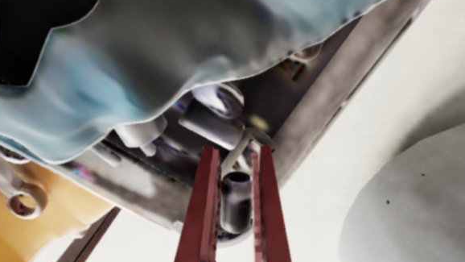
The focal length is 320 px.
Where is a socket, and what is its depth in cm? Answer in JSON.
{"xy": [237, 187], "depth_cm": 12.2}
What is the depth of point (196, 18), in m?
0.15
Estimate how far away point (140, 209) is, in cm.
19.6
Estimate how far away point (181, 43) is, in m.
0.14
